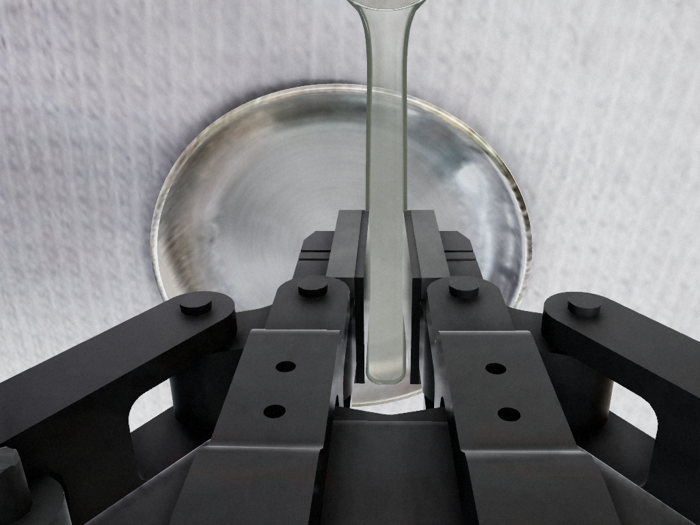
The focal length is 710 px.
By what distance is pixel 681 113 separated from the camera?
23.9cm

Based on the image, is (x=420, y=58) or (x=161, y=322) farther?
(x=420, y=58)

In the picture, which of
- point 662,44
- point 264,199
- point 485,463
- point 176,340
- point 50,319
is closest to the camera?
point 485,463

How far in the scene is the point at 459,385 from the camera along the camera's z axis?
0.082 m

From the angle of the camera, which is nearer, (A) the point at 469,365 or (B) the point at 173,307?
(A) the point at 469,365

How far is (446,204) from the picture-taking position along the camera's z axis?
0.259 m

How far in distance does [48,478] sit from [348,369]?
0.049m

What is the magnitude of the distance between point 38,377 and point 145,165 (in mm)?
172

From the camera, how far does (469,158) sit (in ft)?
0.797

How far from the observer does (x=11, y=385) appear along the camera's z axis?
93 millimetres

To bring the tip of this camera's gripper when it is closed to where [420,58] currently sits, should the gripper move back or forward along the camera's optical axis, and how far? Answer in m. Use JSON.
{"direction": "forward", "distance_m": 0.077}

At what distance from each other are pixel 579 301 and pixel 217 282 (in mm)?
193

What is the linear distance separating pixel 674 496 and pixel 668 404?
1.3 cm

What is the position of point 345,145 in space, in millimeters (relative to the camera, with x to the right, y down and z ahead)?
(-2, -41, 248)

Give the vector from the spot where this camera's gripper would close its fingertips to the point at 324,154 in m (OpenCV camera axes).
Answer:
(-0.017, -0.038, 0.096)

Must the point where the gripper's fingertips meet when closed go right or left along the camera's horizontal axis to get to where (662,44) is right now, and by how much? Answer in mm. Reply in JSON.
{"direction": "right", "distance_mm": 92}

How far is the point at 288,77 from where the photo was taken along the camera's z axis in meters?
0.236

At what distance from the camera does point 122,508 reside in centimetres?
7.4

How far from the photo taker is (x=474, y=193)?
10.01 inches

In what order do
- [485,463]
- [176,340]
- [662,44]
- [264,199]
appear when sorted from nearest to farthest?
[485,463]
[176,340]
[662,44]
[264,199]

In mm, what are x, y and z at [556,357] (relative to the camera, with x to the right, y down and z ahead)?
(31, 14, 107)

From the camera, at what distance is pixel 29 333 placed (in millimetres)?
300

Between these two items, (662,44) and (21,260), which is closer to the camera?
(662,44)

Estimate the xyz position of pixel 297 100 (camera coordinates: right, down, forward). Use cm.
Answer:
(-1.7, -5.3, 23.0)

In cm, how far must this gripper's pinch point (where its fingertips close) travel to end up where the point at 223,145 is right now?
11.1

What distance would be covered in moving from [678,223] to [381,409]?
145 millimetres

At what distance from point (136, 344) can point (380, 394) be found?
20.3 centimetres
